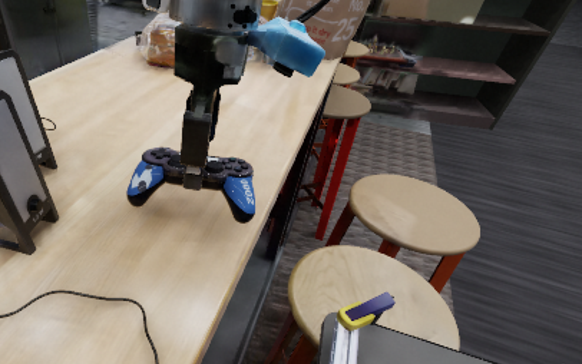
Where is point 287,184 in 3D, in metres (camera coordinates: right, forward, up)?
(-0.039, 1.464, -0.012)

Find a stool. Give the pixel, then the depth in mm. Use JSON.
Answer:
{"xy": [429, 222], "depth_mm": 1091}

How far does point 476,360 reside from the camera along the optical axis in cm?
53.4

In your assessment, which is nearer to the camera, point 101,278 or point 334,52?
point 101,278

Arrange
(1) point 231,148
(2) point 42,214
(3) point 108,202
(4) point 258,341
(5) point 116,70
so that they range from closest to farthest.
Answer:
(2) point 42,214, (3) point 108,202, (1) point 231,148, (5) point 116,70, (4) point 258,341

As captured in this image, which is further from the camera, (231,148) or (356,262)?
(356,262)

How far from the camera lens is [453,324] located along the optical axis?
81.9cm

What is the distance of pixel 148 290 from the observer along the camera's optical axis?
0.343m

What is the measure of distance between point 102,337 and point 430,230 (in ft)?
3.047

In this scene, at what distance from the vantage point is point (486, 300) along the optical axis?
6.070 ft

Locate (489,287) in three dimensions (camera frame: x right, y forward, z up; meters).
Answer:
(0.842, 1.924, -0.492)

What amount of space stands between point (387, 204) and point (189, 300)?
2.797 ft

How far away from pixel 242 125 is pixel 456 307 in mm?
1481

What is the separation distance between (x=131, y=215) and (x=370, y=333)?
36.2 cm

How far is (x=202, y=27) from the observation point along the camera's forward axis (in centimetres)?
32.3

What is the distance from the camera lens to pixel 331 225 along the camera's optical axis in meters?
2.033

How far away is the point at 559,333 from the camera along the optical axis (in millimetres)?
1795

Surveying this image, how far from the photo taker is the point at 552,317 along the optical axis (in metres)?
1.861
